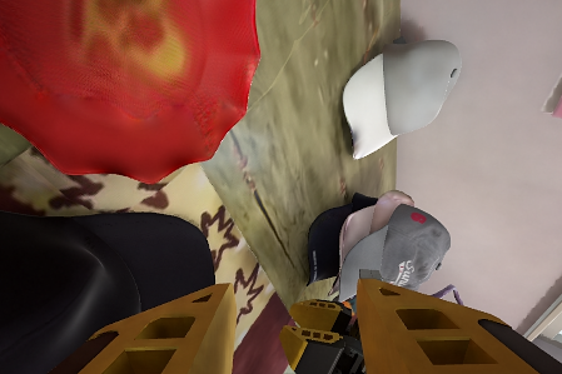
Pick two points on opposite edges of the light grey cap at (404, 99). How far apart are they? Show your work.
Actual size ≈ 14.4 cm
Opposite edges: (381, 53), (419, 128)
Size in the image = sqrt((419 - 381)^2 + (128 - 53)^2) = 84 px
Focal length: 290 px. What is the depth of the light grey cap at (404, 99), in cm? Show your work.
Distance = focal length * actual size / size in the image = 290 * 14.4 / 84 = 49.7 cm
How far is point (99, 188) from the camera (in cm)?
21.3
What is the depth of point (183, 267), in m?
0.269
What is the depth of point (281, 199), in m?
0.409
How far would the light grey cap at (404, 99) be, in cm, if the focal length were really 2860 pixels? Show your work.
Distance = focal length * actual size / size in the image = 2860 * 14.4 / 84 = 490.3 cm
